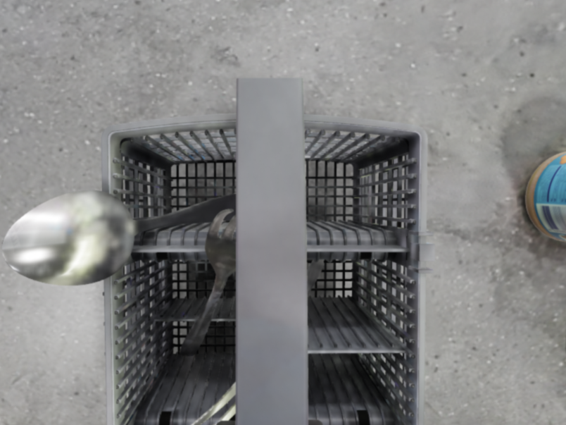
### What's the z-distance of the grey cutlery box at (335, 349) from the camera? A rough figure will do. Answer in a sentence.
The grey cutlery box at (335, 349) appears at a camera distance of 8 inches.

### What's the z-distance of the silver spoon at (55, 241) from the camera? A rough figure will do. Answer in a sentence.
The silver spoon at (55, 241) appears at a camera distance of 6 inches.

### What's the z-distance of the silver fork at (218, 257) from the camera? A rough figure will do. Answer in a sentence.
The silver fork at (218, 257) appears at a camera distance of 8 inches.

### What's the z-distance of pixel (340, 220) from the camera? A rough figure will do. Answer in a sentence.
Pixel (340, 220) appears at a camera distance of 12 inches.

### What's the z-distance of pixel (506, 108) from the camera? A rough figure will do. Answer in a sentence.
Pixel (506, 108) appears at a camera distance of 14 inches.

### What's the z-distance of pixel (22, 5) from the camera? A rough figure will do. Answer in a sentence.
Pixel (22, 5) appears at a camera distance of 12 inches.

